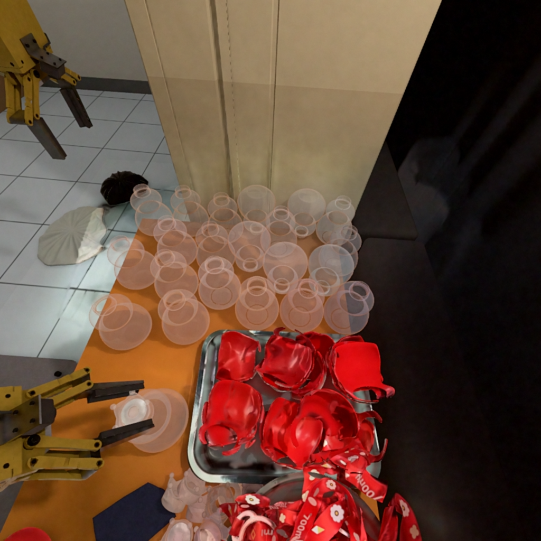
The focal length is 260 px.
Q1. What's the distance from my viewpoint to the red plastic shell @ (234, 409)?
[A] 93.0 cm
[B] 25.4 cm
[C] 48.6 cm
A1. [C] 48.6 cm

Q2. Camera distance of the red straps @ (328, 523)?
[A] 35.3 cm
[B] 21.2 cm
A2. [A] 35.3 cm

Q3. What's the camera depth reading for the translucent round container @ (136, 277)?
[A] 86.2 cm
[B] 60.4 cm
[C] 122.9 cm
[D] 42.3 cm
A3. [B] 60.4 cm

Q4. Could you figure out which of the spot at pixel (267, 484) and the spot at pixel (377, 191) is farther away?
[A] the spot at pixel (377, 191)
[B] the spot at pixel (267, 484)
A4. [A] the spot at pixel (377, 191)

